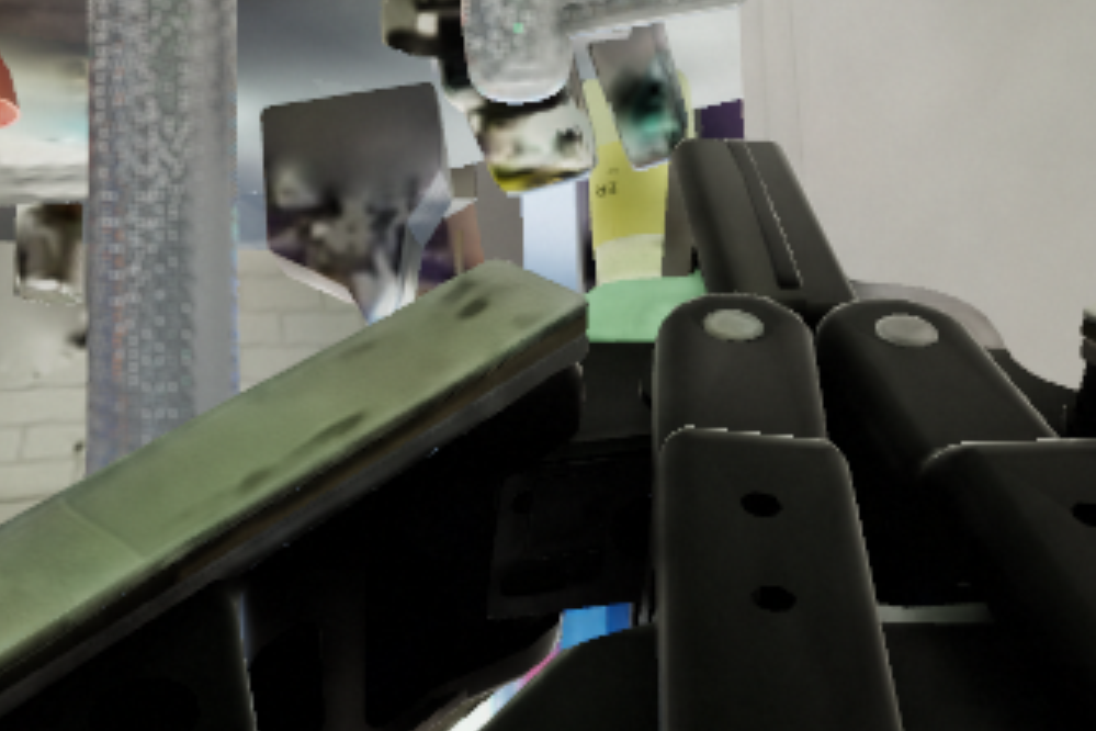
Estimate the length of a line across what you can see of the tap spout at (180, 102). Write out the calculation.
Real span ≈ 1.9 cm
Endpoints: (88, 101), (236, 103)
Apparent span = √((236 − 88)² + (103 − 101)²) = 148 px
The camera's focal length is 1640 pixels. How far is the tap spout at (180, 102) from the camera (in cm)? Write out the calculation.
Depth = focal length × real span / apparent span = 1640 × 1.9 / 148 = 21.1 cm
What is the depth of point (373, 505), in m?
0.108
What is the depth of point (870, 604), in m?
0.090
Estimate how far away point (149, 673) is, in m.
0.090
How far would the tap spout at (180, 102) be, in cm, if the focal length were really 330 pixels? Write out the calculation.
Depth = focal length × real span / apparent span = 330 × 1.9 / 148 = 4.2 cm
